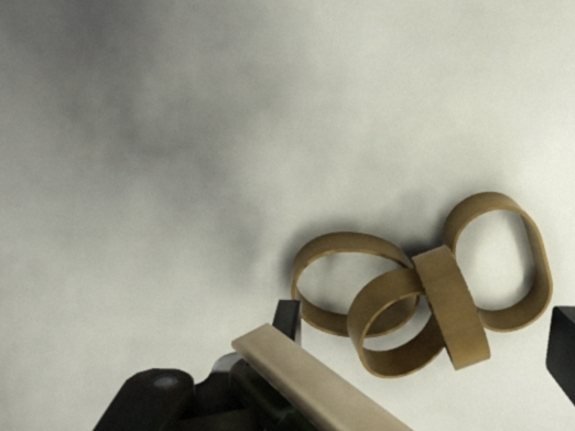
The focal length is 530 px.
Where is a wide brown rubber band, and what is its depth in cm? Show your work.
Location: (447, 302)
Edge pixels: (430, 250), (474, 364)
Apparent size = sqrt((474 - 430)**2 + (364 - 250)**2) = 122 px
Actual size ~ 3.9 cm
Distance = focal length * actual size / apparent size = 530 * 3.9 / 122 = 16.9 cm
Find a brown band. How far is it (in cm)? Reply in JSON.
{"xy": [369, 300], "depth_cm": 17.0}
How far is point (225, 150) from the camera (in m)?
0.168
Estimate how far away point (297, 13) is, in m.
0.153
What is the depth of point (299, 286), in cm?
19.2
